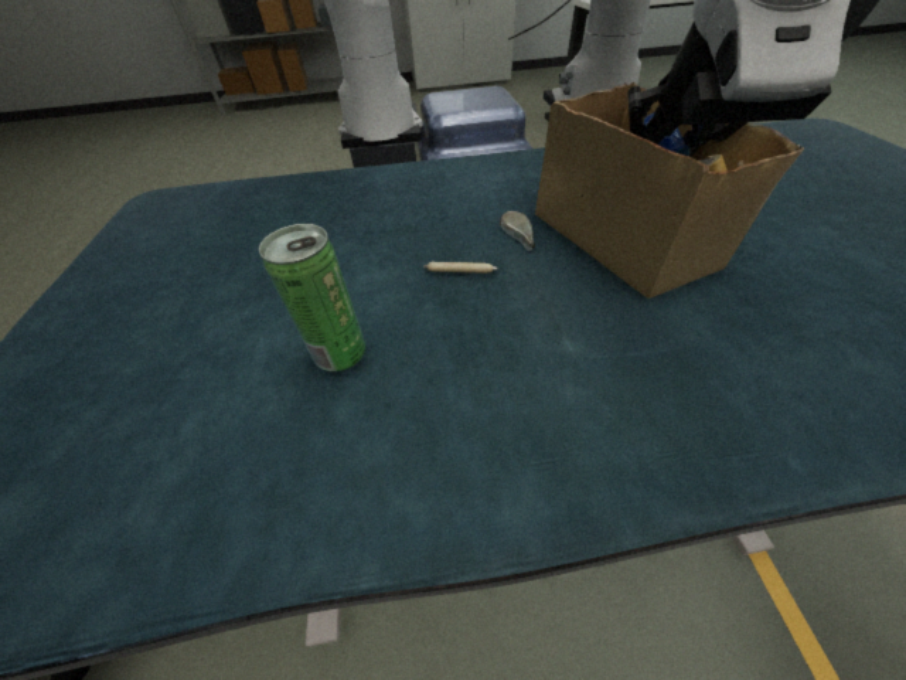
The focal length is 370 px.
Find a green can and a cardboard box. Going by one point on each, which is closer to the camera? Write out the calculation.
Green can: at (297, 245), depth ≈ 30.9 cm
Cardboard box: at (663, 216), depth ≈ 38.4 cm
Comparison: 30.9 < 38.4
Closer to the camera: green can
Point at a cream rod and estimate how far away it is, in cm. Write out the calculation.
Pixel: (442, 267)
Edges: (423, 266), (498, 268)
Apparent size = √((498 − 423)² + (268 − 266)²) = 75 px
Actual size ≈ 9.9 cm
Depth = focal length × actual size ÷ apparent size = 370 × 9.9 ÷ 75 = 48.8 cm
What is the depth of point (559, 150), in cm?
48.1
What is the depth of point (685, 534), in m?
0.28
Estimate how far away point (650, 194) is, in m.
0.39
